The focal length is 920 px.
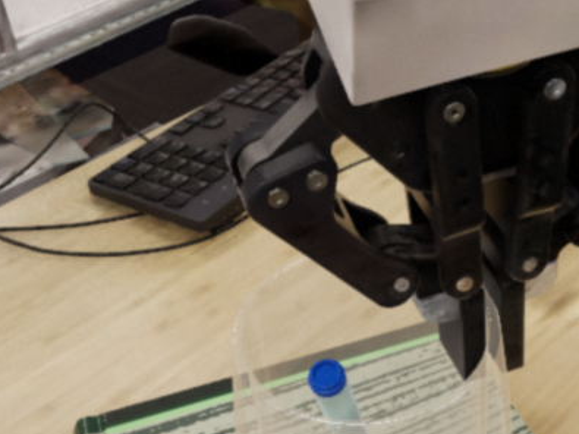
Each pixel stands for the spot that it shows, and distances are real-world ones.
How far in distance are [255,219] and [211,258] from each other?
0.425m

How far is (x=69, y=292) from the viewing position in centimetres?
62.7

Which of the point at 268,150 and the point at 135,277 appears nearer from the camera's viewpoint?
the point at 268,150

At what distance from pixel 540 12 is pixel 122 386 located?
0.475 meters

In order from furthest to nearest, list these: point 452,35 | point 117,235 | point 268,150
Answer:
point 117,235 > point 268,150 > point 452,35

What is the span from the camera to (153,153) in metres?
0.735

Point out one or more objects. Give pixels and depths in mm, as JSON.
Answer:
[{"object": "marker", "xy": [329, 386], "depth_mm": 227}]

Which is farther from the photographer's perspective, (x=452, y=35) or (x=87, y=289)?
(x=87, y=289)

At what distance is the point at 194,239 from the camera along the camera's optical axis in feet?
2.170

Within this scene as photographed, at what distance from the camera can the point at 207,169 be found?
27.50 inches

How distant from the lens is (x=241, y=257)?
63.9 centimetres

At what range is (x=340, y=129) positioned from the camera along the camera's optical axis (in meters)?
0.217

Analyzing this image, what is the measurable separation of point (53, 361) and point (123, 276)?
0.280 ft

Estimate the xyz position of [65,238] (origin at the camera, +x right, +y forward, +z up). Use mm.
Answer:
(-164, 680, -16)

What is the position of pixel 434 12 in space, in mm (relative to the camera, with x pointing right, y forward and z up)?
(16, 102, 23)

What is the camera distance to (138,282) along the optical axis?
62.8 centimetres

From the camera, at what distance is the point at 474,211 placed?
0.756ft

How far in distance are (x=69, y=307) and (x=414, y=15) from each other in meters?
0.543
